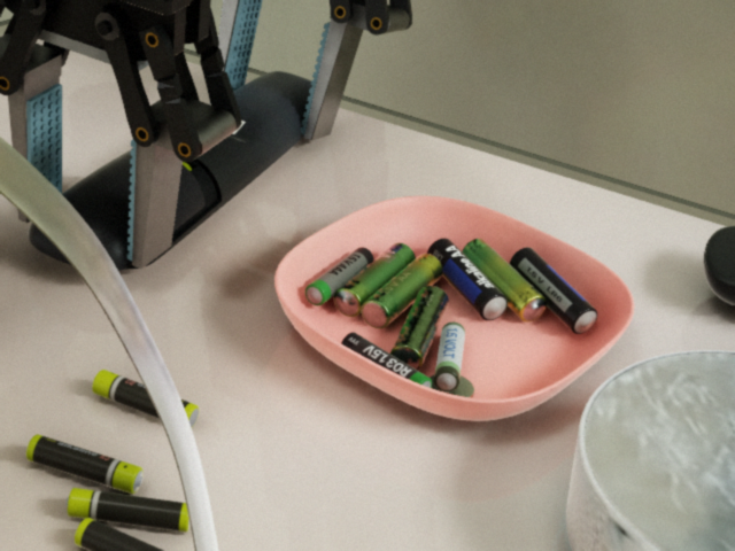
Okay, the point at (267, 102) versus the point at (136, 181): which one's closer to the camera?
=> The point at (136, 181).
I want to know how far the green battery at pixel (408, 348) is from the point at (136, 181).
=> About 132 mm.
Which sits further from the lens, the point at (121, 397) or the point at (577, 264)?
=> The point at (577, 264).
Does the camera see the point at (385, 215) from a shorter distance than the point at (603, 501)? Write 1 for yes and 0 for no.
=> 0
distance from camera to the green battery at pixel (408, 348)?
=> About 609 mm.
